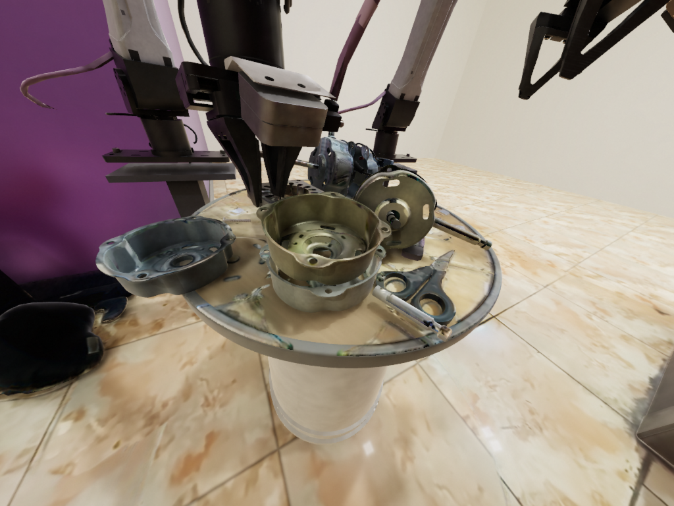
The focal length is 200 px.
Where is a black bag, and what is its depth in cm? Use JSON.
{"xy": [64, 352], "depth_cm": 47.6}
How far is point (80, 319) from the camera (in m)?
0.552
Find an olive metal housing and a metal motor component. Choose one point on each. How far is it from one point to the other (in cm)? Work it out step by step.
Olive metal housing: pixel (293, 214), depth: about 18.0 cm
Metal motor component: pixel (406, 193), depth: about 17.9 cm
Difference in the image plane: about 10.4 cm
Depth difference = 18.0 - 17.9 = 0.1 cm
Total distance = sqrt(difference in the image plane^2 + depth difference^2) = sqrt(10.4^2 + 0.1^2) = 10.4 cm
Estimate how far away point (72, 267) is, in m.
0.627
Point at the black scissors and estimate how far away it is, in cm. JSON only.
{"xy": [433, 292], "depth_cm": 16.5}
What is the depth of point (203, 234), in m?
0.201
